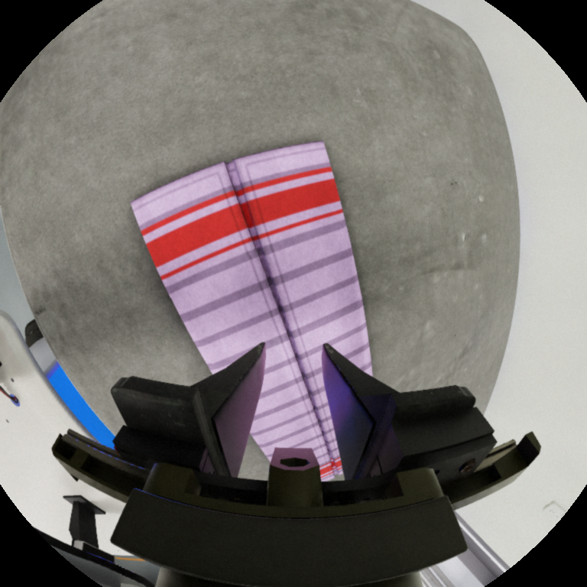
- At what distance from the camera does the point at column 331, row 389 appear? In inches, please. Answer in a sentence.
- In this image, the depth of the point at column 331, row 389 is roughly 4.1 inches.
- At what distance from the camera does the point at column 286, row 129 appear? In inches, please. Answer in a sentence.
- In this image, the depth of the point at column 286, row 129 is roughly 6.6 inches.
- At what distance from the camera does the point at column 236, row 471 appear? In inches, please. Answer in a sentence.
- In this image, the depth of the point at column 236, row 471 is roughly 3.0 inches.
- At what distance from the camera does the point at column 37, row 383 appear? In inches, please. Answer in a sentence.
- In this image, the depth of the point at column 37, row 383 is roughly 5.7 inches.
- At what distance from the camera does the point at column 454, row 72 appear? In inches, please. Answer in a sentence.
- In this image, the depth of the point at column 454, row 72 is roughly 7.7 inches.
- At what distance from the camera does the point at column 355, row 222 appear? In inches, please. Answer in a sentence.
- In this image, the depth of the point at column 355, row 222 is roughly 8.4 inches.
